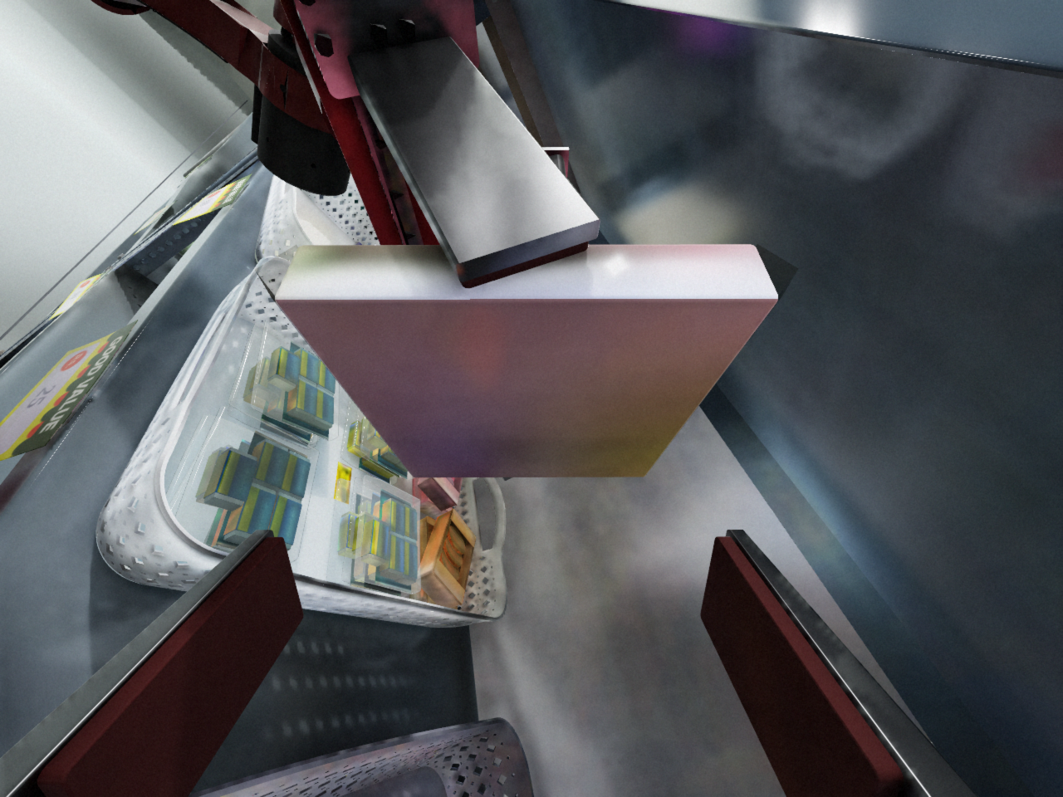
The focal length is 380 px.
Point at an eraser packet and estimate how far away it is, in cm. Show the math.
Pixel: (395, 569)
Edge pixels: (386, 587), (395, 487)
Size in pixels = sqrt((395 - 386)**2 + (587 - 487)**2) = 100 px
True size ~ 9.1 cm
Depth = focal length * true size / size in pixels = 380 * 9.1 / 100 = 34.6 cm
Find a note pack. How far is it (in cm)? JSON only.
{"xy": [612, 378], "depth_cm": 8.1}
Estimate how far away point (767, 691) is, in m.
0.064
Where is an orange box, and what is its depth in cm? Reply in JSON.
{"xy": [441, 558], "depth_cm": 38.0}
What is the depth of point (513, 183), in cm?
6.5
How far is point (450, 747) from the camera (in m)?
0.304
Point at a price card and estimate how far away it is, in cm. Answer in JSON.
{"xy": [47, 403], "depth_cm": 22.5}
